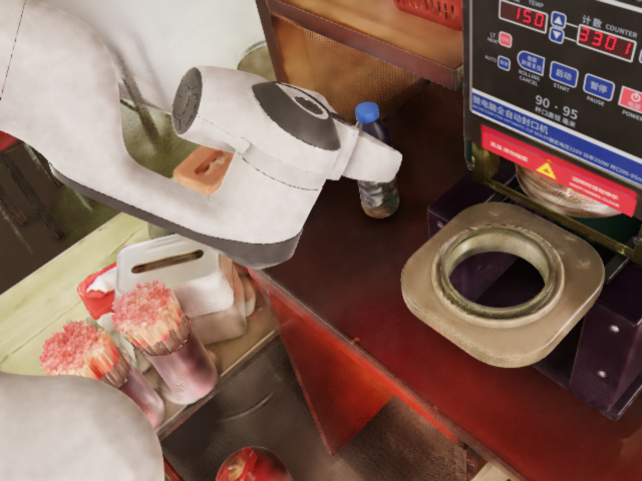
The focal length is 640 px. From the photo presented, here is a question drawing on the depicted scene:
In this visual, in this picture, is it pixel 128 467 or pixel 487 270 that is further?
pixel 487 270

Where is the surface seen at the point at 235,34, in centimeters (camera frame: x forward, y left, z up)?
(202.8, 27.4, 65.8)

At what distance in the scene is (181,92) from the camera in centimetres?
64.6

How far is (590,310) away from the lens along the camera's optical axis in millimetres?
574

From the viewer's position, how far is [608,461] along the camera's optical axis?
640 mm

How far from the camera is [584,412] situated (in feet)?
2.22

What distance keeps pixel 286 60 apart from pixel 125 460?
2.093 ft

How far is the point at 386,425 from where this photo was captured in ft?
5.12

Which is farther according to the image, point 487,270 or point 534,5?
point 487,270

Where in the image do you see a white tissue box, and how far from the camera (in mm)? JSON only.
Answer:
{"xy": [188, 302], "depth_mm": 1114}

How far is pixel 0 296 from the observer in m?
1.40

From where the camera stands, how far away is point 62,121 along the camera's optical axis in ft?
1.66

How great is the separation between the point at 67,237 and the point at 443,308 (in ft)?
6.23

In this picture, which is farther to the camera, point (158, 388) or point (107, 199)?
point (158, 388)

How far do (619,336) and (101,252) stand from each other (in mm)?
1156

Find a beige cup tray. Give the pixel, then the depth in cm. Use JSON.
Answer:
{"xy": [504, 346], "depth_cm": 53.6}

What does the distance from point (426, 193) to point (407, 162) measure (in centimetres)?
7.6

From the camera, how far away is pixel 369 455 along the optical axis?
151.7cm

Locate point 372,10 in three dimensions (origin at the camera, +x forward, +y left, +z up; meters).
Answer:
(0.713, -0.058, 0.258)
